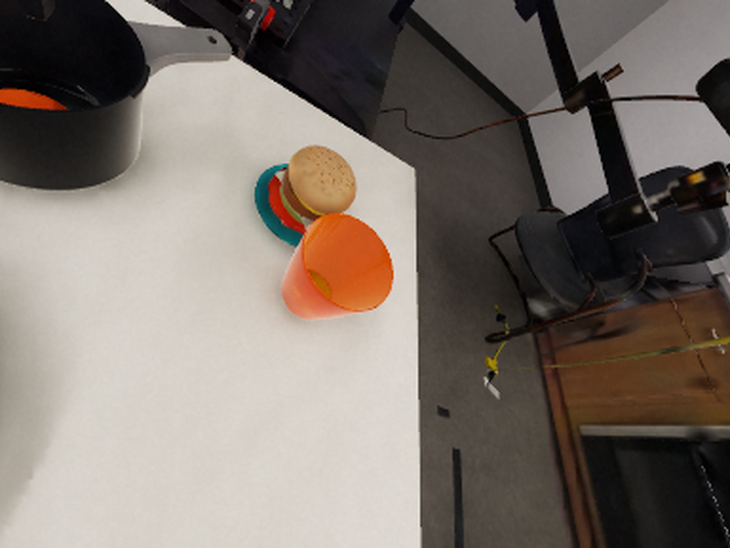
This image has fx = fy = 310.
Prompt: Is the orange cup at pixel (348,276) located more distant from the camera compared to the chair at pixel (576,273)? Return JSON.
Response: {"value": false}

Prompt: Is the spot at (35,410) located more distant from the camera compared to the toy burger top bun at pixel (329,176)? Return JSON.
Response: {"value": false}

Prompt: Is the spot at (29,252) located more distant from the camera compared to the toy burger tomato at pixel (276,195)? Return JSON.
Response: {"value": false}

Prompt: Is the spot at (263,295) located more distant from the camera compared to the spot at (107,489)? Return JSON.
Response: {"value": true}

